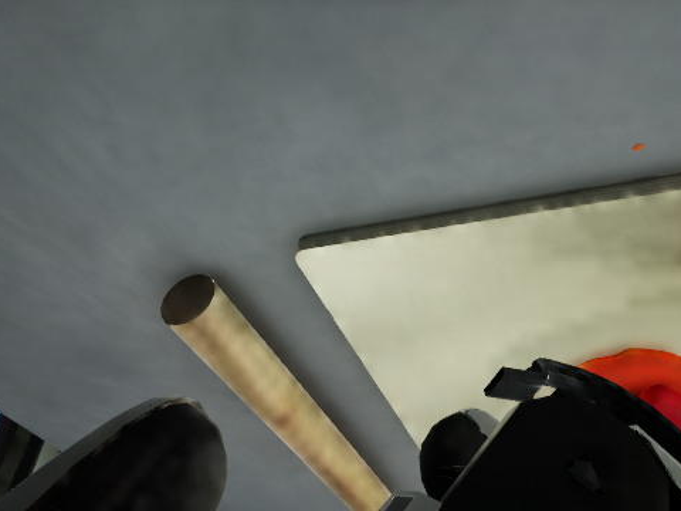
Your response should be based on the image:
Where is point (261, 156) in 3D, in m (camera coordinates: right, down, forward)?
(-0.027, -0.034, 0.229)

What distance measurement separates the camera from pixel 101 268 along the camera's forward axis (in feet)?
0.962

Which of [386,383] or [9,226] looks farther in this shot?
[386,383]

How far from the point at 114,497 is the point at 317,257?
0.151 meters

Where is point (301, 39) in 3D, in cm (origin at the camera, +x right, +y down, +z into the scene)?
(-1.1, -6.2, 19.1)

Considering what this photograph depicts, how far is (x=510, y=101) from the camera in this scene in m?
0.199

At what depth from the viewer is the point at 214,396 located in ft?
1.241

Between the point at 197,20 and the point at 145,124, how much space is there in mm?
47

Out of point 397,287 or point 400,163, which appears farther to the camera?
point 397,287

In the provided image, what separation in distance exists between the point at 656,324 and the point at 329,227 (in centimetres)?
13.2

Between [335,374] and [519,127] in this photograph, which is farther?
[335,374]

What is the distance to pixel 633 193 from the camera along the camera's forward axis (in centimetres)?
21.2

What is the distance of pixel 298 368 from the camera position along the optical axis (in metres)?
0.341

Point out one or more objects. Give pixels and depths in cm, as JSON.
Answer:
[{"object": "wooden rolling pin", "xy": [190, 305], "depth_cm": 27.4}, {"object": "orange dough", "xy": [643, 369], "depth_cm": 28.0}]

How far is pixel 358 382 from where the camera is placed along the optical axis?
1.130ft

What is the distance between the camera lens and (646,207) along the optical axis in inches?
8.44

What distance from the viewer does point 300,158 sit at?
0.745ft

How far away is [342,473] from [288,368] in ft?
0.267
